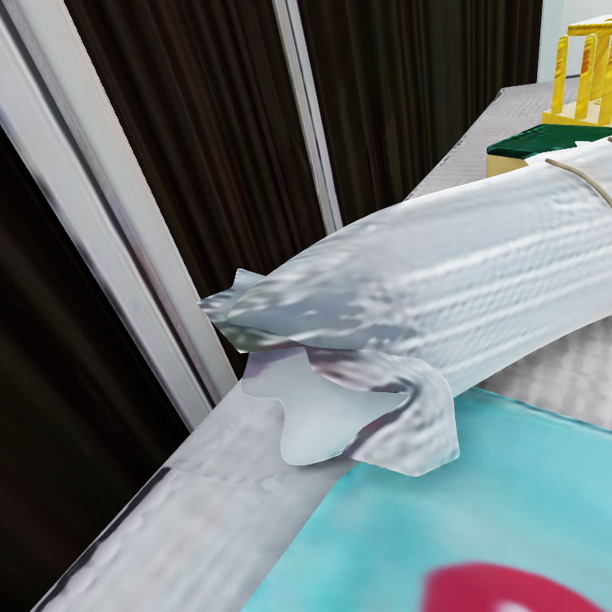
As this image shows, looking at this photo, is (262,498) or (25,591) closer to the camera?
(262,498)

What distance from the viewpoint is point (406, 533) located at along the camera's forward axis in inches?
4.50

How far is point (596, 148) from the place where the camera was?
0.495ft

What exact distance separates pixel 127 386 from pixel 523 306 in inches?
8.09

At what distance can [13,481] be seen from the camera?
0.196 meters

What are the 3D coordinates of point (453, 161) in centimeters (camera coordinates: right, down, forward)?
(13.6, -13.4, 37.5)

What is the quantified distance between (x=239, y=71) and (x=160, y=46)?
134mm

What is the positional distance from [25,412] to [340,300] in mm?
171

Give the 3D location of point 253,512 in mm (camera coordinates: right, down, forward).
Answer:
(-18, 72, 140)

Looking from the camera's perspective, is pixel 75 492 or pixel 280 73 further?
pixel 280 73

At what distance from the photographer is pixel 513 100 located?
19.69 inches

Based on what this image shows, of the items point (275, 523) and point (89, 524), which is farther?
point (89, 524)

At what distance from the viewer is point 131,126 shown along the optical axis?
21.8cm

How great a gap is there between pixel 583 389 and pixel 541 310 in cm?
4.3

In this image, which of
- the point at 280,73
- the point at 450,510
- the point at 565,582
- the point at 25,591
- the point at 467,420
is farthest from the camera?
the point at 280,73

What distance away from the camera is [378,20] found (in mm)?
579

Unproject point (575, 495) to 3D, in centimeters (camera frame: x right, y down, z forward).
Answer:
(7.4, 5.2, 11.1)

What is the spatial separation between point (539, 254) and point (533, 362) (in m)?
0.056

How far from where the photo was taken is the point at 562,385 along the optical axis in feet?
0.500

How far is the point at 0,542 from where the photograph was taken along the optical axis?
0.650 ft

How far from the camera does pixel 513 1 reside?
715 millimetres

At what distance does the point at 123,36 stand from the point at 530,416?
0.265 m

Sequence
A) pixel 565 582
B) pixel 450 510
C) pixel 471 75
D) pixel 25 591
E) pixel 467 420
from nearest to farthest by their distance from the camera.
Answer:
pixel 565 582 → pixel 450 510 → pixel 467 420 → pixel 25 591 → pixel 471 75
